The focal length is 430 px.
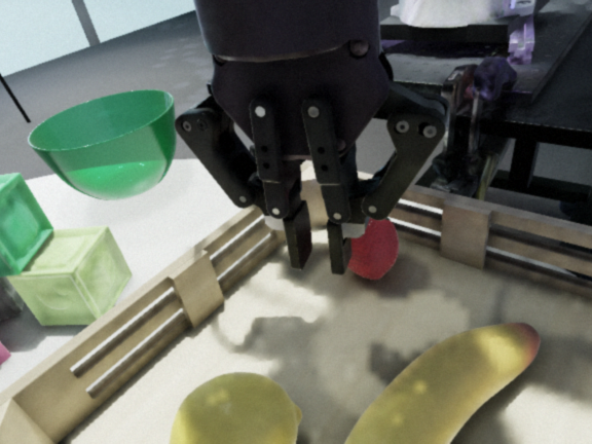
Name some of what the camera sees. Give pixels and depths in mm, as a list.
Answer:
- yellow banana (490, 354): 216 mm
- green bowl (126, 160): 416 mm
- yellow-green cube (73, 282): 300 mm

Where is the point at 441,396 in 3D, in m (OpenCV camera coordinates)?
(0.068, 0.081, 0.199)

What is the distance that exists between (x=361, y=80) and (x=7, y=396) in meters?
0.230

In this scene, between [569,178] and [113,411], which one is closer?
[113,411]

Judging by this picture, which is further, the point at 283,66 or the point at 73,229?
the point at 73,229

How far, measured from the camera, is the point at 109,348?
25.7 cm

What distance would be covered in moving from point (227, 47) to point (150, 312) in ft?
0.604

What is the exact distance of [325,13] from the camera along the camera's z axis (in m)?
0.148

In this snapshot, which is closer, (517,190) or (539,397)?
(539,397)

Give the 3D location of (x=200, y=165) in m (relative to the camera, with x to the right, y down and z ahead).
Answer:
(-0.114, -0.067, 0.512)

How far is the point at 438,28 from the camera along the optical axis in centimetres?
54.0

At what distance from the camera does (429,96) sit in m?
0.187

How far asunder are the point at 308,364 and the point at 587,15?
0.648m

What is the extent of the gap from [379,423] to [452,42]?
558mm

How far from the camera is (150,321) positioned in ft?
0.894

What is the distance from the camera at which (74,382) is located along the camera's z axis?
241 millimetres

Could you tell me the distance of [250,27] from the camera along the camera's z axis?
5.91 inches

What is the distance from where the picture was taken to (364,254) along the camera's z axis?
29.5 centimetres
